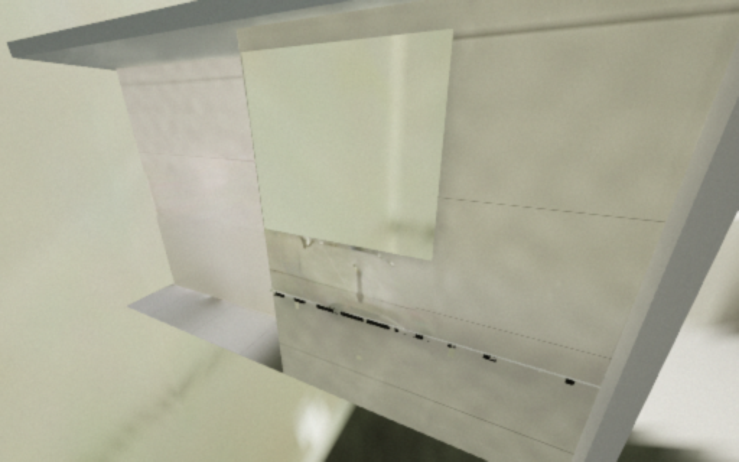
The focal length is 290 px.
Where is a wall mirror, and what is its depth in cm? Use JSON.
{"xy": [311, 120], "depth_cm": 142.8}
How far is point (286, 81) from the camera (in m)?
1.41
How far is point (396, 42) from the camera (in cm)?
115.7
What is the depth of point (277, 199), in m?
1.69
